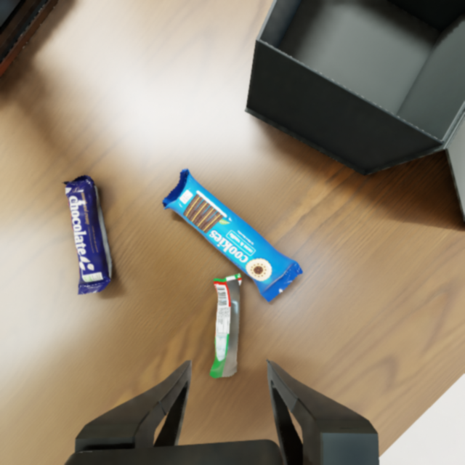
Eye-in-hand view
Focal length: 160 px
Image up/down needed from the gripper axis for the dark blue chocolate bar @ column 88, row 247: up
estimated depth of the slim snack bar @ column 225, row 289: 0.199 meters
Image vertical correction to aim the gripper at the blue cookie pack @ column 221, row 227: up
